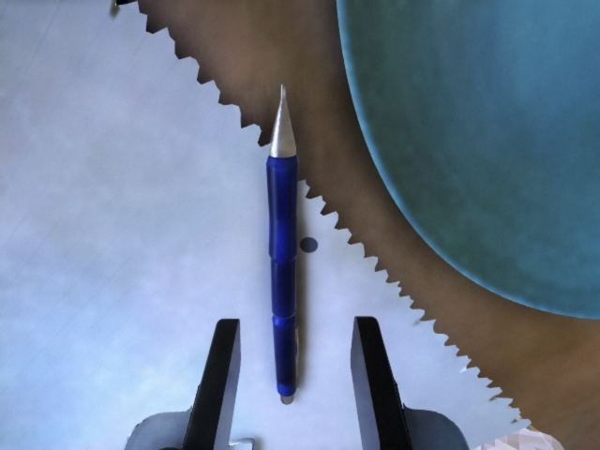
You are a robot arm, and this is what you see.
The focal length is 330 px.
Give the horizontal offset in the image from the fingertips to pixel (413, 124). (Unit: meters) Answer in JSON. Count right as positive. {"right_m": 0.04}
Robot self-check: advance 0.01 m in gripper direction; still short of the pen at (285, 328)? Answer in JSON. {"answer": true}
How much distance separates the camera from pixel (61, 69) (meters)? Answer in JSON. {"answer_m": 0.09}
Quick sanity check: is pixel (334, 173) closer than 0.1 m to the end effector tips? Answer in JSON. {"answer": true}
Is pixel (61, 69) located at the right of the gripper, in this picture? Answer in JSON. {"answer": false}
